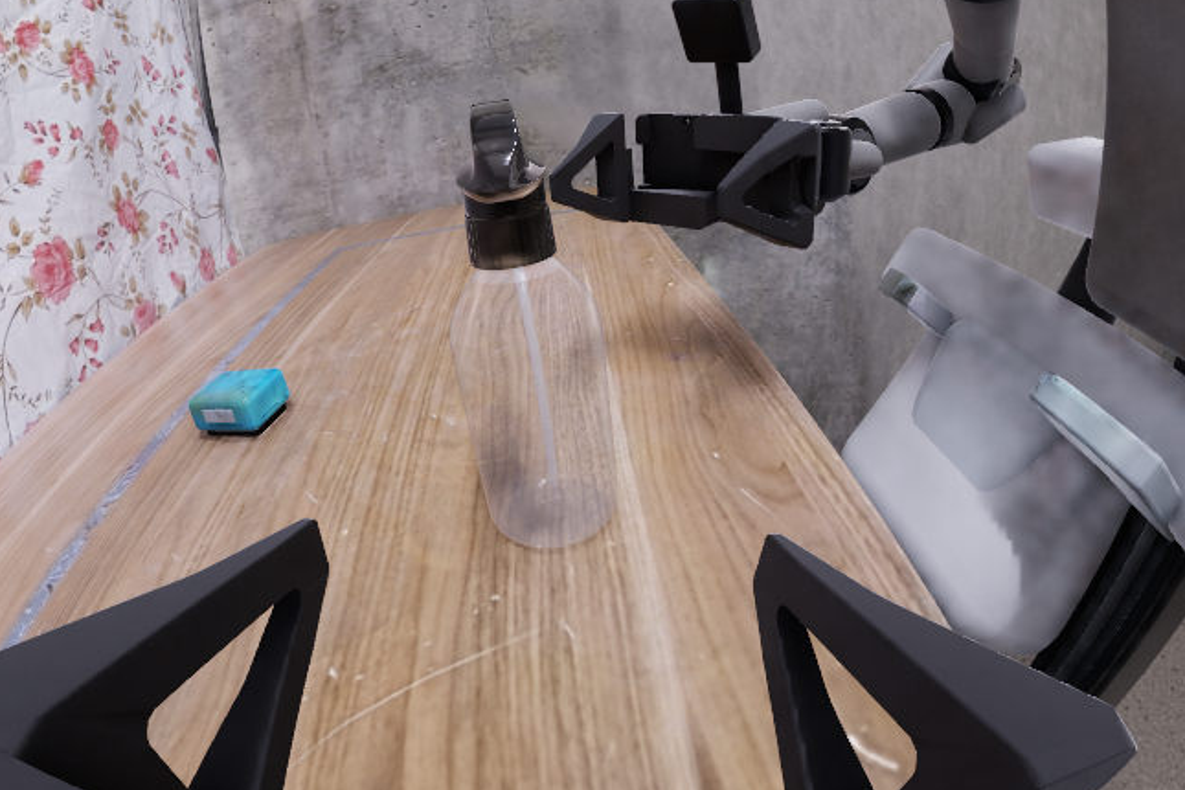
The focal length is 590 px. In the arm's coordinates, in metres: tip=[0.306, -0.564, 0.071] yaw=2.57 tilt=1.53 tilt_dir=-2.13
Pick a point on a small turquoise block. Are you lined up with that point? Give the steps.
Small turquoise block: pixel (263, 392)
Going straight down, the gripper lands at: (588, 771)
Offset right in the image ≈ -0.219 m
Offset up in the image ≈ 0.248 m
Image right, in the arm's axes = (cos(yaw), sin(yaw)) = (cos(2.57), sin(2.57)) = (-0.841, 0.541)
Image up, in the arm's axes = (-sin(yaw), cos(yaw)) = (-0.541, -0.841)
Move = offset right · image right + offset up · image up = -0.219 · (-0.841, 0.541) + 0.248 · (-0.541, -0.841) = (0.050, -0.327) m
Target = tip + move = (0.306, -0.564) + (0.050, -0.327) = (0.356, -0.891) m
Distance to move = √(0.050² + (-0.327)²) = 0.331 m
Lined up (within 0.02 m)? 0.331 ≥ 0.02, so no
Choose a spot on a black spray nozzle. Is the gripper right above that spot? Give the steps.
Black spray nozzle: pixel (519, 221)
Going straight down, the gripper lands at: (588, 771)
Offset right in the image ≈ -0.008 m
Offset up in the image ≈ 0.116 m
Image right, in the arm's axes = (cos(yaw), sin(yaw)) = (cos(2.57), sin(2.57)) = (-0.841, 0.541)
Image up, in the arm's axes = (-sin(yaw), cos(yaw)) = (-0.541, -0.841)
Move = offset right · image right + offset up · image up = -0.008 · (-0.841, 0.541) + 0.116 · (-0.541, -0.841) = (-0.056, -0.102) m
Target = tip + move = (0.306, -0.564) + (-0.056, -0.102) = (0.250, -0.666) m
Distance to move = √((-0.056)² + (-0.102)²) = 0.116 m
Lined up (within 0.02 m)? 0.116 ≥ 0.02, so no
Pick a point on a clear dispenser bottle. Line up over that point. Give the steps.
Clear dispenser bottle: pixel (526, 357)
Going straight down, the gripper lands at: (588, 771)
Offset right in the image ≈ -0.010 m
Offset up in the image ≈ 0.101 m
Image right, in the arm's axes = (cos(yaw), sin(yaw)) = (cos(2.57), sin(2.57)) = (-0.841, 0.541)
Image up, in the arm's axes = (-sin(yaw), cos(yaw)) = (-0.541, -0.841)
Move = offset right · image right + offset up · image up = -0.010 · (-0.841, 0.541) + 0.101 · (-0.541, -0.841) = (-0.046, -0.090) m
Target = tip + move = (0.306, -0.564) + (-0.046, -0.090) = (0.260, -0.654) m
Distance to move = √((-0.046)² + (-0.090)²) = 0.101 m
Lined up already (within 0.02 m)? 0.101 ≥ 0.02, so no
